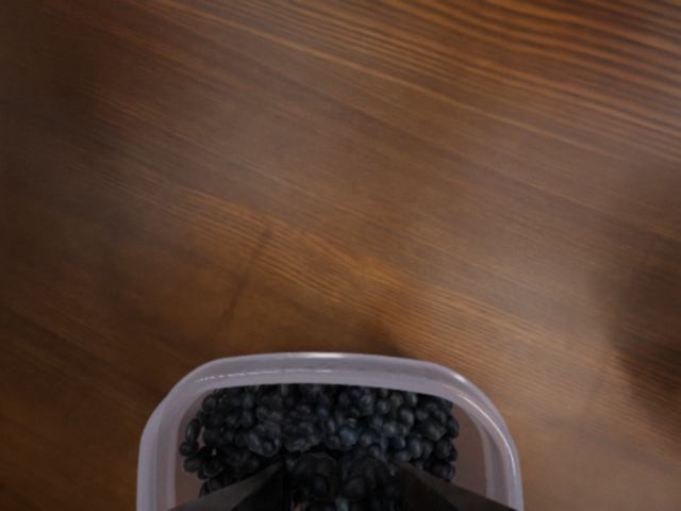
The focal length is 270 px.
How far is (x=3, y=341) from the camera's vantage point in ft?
0.683

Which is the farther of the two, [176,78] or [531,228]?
[176,78]

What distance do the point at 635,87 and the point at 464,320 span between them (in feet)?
0.615

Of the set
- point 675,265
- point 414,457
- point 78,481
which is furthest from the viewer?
point 78,481

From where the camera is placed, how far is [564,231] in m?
0.179

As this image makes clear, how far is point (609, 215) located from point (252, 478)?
0.241 m

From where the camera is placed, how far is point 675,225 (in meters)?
0.174

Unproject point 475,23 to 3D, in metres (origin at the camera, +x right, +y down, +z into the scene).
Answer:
(0.092, -0.158, 0.186)

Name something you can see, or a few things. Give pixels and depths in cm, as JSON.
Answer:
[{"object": "clear plastic container", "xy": [482, 463], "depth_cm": 12.0}]

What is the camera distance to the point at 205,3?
20.2 cm

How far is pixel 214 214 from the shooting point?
198mm

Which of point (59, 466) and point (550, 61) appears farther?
point (59, 466)

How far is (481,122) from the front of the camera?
7.26 inches

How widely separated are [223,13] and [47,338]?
0.903ft

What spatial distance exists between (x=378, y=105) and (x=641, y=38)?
0.174 m

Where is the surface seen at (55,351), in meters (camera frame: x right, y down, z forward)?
(-0.213, 0.072, 0.205)

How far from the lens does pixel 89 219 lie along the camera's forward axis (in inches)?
8.08

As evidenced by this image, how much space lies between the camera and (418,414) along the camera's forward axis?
5.53 inches
